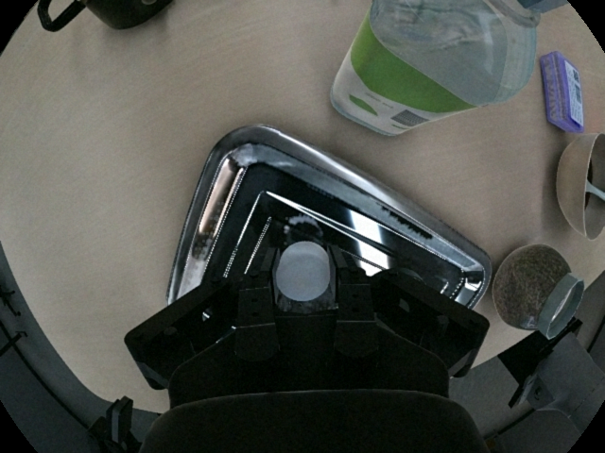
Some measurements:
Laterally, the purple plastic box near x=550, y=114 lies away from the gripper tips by 25.4 centimeters to the right.
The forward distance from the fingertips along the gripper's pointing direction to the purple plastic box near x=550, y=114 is 1.4 centimeters.
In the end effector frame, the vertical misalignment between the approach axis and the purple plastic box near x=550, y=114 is 14.0 centimeters up.
